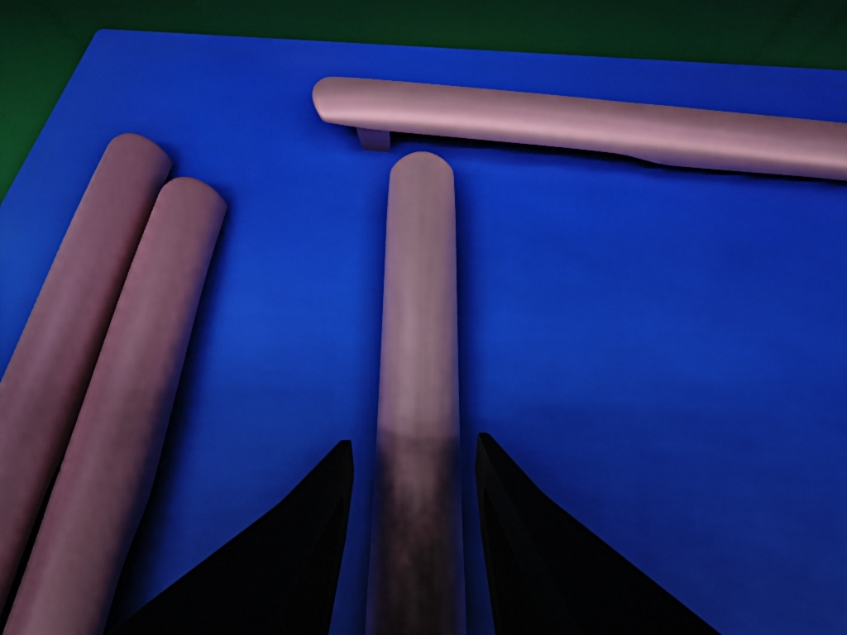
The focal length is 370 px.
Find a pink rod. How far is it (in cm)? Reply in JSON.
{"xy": [410, 483], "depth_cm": 10.7}
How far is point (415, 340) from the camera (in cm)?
12.0
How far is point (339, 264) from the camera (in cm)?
15.2
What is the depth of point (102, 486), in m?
0.110
